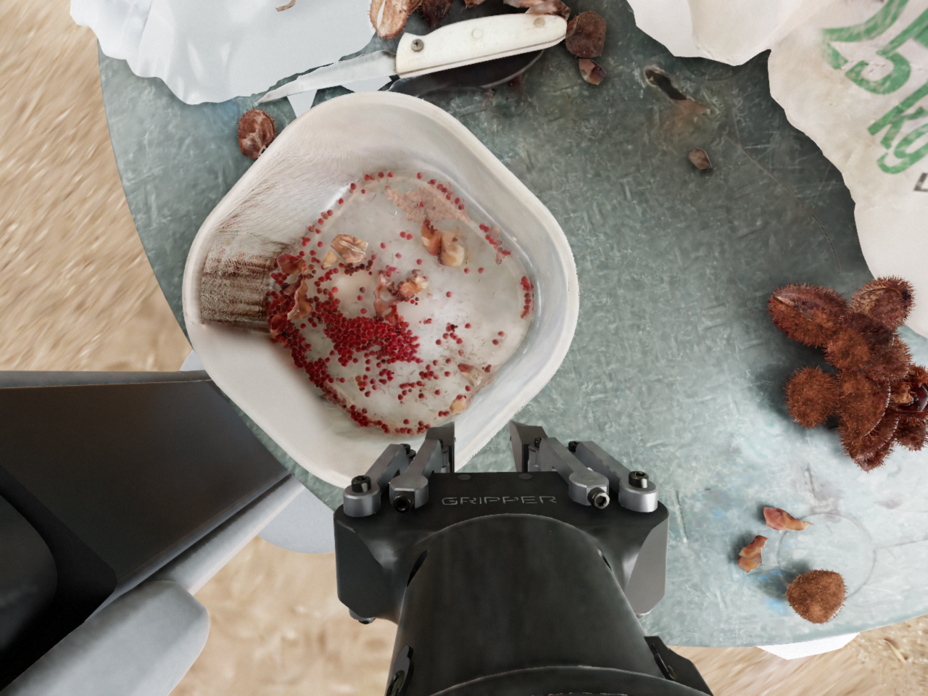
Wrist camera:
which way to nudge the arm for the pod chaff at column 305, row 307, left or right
left

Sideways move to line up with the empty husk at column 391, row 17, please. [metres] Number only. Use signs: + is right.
-0.062

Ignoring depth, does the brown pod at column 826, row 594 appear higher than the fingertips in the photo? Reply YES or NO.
NO

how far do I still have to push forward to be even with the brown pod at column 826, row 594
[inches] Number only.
2.0

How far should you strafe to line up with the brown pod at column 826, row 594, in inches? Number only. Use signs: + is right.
+9.9

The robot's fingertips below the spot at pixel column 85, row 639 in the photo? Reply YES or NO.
NO

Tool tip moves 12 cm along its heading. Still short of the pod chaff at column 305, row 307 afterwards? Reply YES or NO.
NO

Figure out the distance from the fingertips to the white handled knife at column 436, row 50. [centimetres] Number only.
26.0

